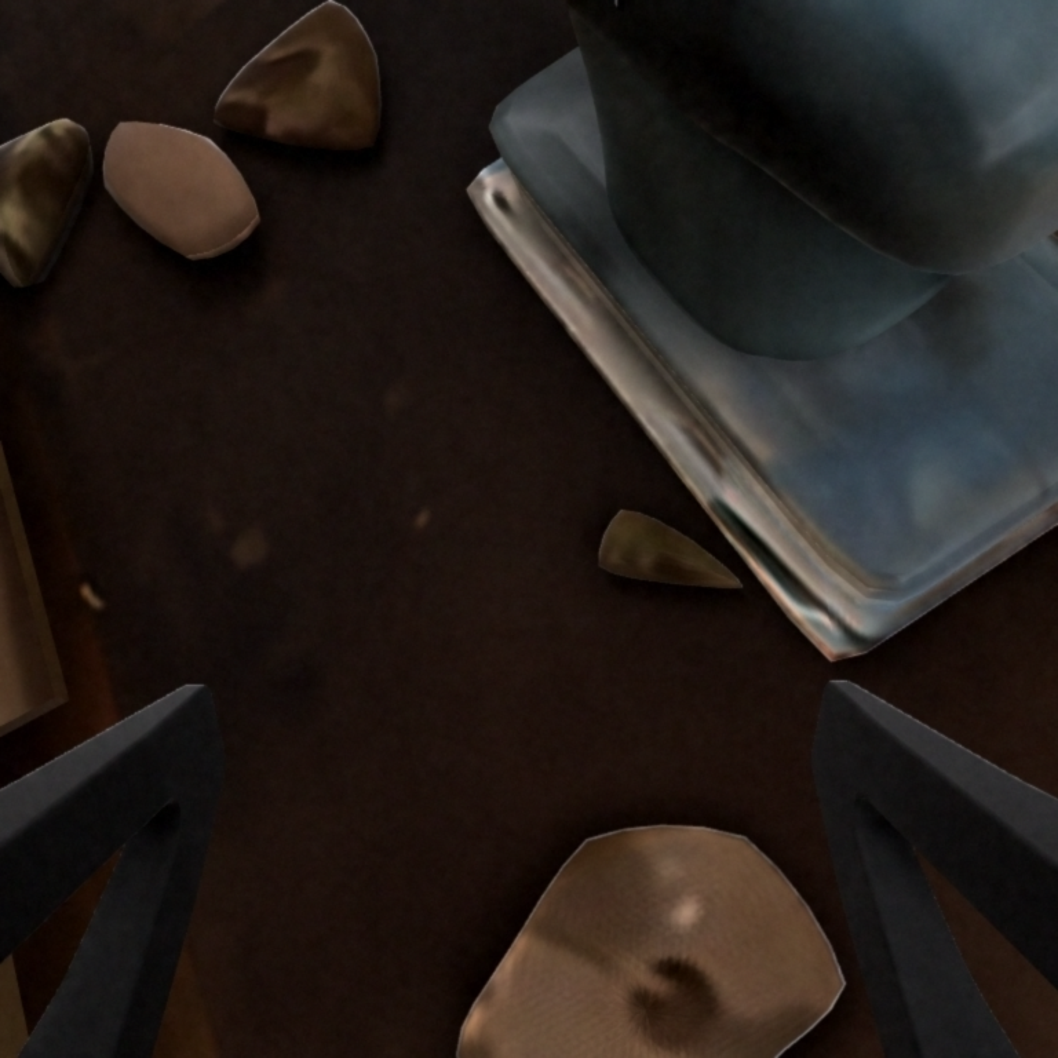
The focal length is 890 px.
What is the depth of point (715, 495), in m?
0.226
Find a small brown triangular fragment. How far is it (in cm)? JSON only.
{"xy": [328, 69], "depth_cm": 29.2}
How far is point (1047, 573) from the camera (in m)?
0.211
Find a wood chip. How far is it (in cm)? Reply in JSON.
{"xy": [663, 550], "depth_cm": 22.2}
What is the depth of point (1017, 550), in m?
0.210
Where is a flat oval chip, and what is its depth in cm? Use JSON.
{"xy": [161, 190], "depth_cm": 27.9}
